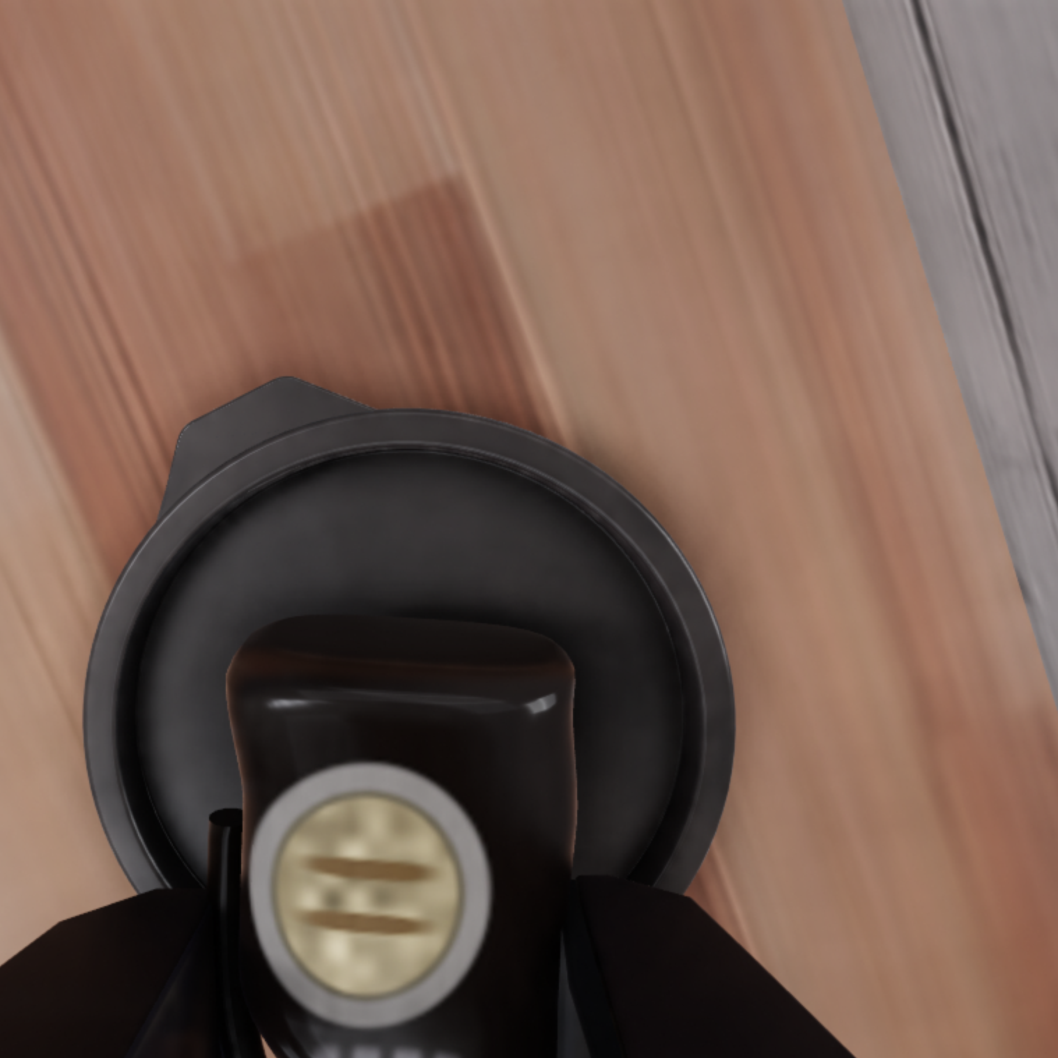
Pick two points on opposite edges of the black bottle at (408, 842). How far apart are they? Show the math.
Real size ≈ 3.0 cm
Opposite edges: (208, 842), (573, 842)
Apparent size = 573 - 208 = 365 px
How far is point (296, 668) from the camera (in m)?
0.07
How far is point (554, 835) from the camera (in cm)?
7.1
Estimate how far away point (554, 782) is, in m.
0.07
